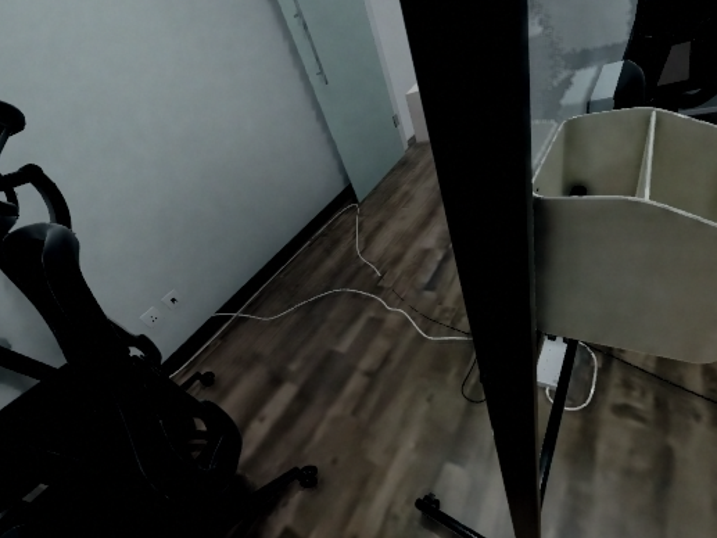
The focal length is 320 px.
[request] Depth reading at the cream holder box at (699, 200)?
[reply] Roughly 21.6 cm
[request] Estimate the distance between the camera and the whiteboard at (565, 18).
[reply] Roughly 20.3 cm
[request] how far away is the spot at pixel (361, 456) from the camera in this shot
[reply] Roughly 106.9 cm
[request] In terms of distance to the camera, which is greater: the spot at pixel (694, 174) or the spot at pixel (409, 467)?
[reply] The spot at pixel (409, 467)
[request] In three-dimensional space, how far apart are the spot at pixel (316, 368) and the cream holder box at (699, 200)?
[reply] Roughly 140.6 cm
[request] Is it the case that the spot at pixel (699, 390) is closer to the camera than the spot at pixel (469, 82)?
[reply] No
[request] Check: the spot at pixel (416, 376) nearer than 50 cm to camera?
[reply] No
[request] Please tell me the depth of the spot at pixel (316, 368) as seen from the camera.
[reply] Roughly 145.8 cm
